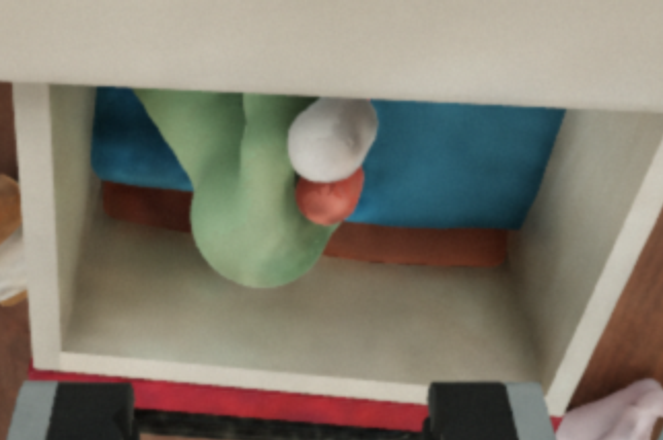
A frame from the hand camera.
Determine whether the point at column 538, row 350 is within 5 cm of the end-effector fingertips. Reply YES or NO. Answer: NO
Say how far the tool tip is from the point at column 511, row 367. (in cm) Just the number. Answer: 8.5
Project the fingertip-to-point at column 589, row 70 vector onto the approach axis: how long is it? (in cm) Just the number. Answer: 2.7
Left/right offset of the point at column 589, row 70 with respect to the end effector? (in cm) Just the number. Positive means left. Answer: -4.2
